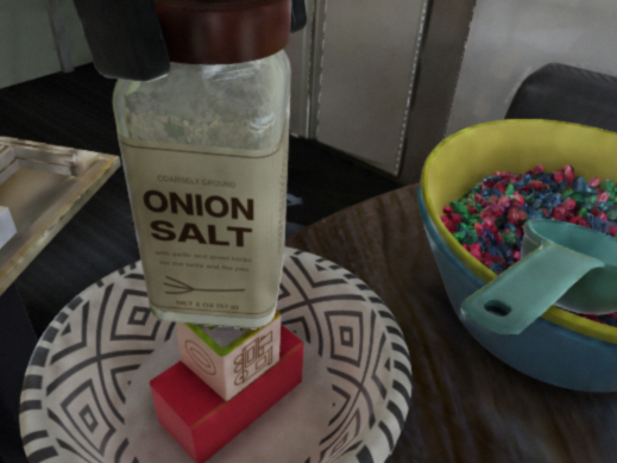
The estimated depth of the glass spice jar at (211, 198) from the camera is 15.1 cm.
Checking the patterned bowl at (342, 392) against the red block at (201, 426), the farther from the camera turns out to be the patterned bowl.
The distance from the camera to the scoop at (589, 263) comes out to 22.0 cm.
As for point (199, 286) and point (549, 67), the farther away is point (549, 67).
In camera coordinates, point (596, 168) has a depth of 32.1 cm.
